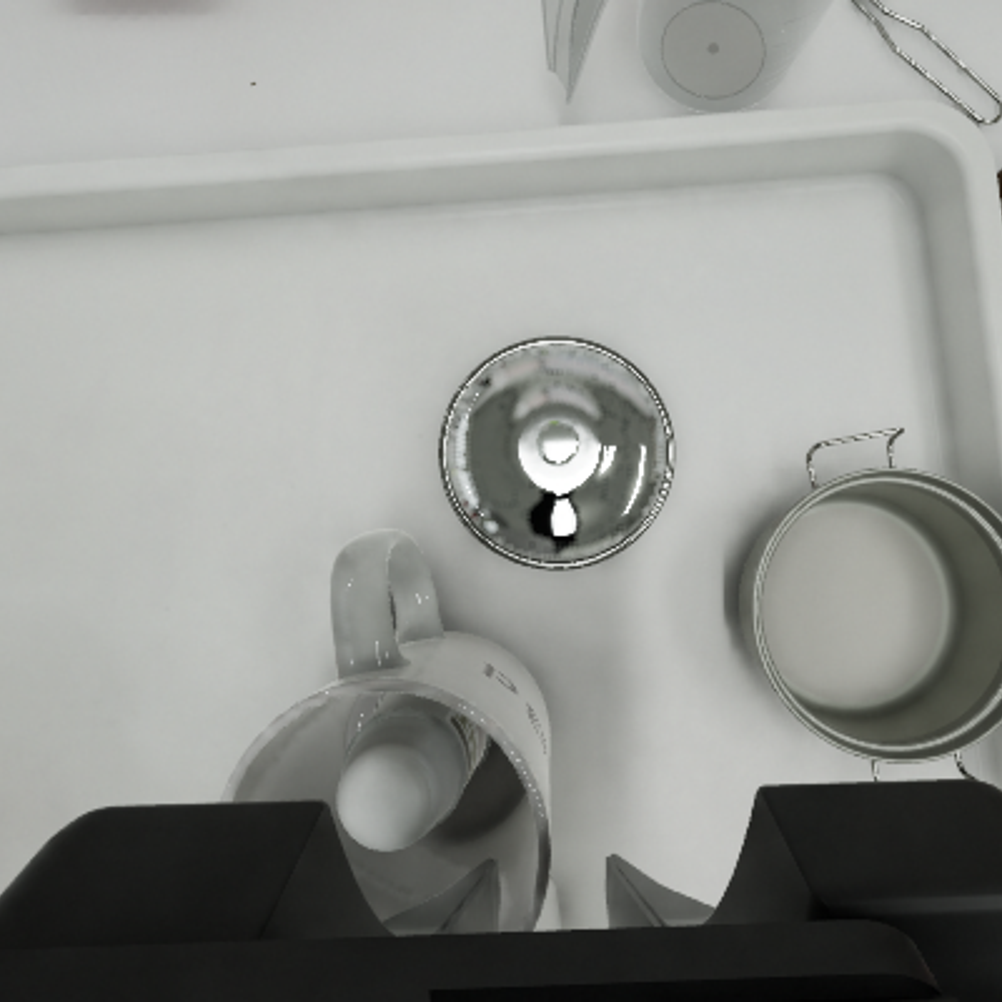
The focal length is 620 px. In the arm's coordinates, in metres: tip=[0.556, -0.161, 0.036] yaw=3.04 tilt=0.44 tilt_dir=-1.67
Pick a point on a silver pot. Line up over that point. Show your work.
Silver pot: pixel (933, 667)
Where the gripper would land: (551, 743)
Error right in the image ~ 0.151 m
Error up in the image ~ 0.024 m
Image right, in the arm's axes = (cos(yaw), sin(yaw)) = (cos(3.04), sin(3.04)) = (-0.995, 0.101)
Image up, in the arm's axes = (-sin(yaw), cos(yaw)) = (-0.101, -0.995)
Move = error right * image right + error up * image up = 0.151 * (-0.995, 0.101) + 0.024 * (-0.101, -0.995) = (-0.153, -0.009) m
Target = tip + move = (0.556, -0.161) + (-0.153, -0.009) = (0.403, -0.170) m
Length of the move = sqrt((-0.153)**2 + (-0.009)**2) = 0.153 m
Lined up to begin with (within 0.02 m)? 0.153 >= 0.02, so no
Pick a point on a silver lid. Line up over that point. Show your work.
Silver lid: pixel (597, 482)
Where the gripper would land: (551, 743)
Error right in the image ~ 0.020 m
Error up in the image ~ 0.101 m
Image right, in the arm's axes = (cos(yaw), sin(yaw)) = (cos(3.04), sin(3.04)) = (-0.995, 0.101)
Image up, in the arm's axes = (-sin(yaw), cos(yaw)) = (-0.101, -0.995)
Move = error right * image right + error up * image up = 0.020 * (-0.995, 0.101) + 0.101 * (-0.101, -0.995) = (-0.030, -0.098) m
Target = tip + move = (0.556, -0.161) + (-0.030, -0.098) = (0.526, -0.259) m
Length of the move = sqrt((-0.030)**2 + (-0.098)**2) = 0.102 m
Lined up to begin with (within 0.02 m)? 0.102 >= 0.02, so no
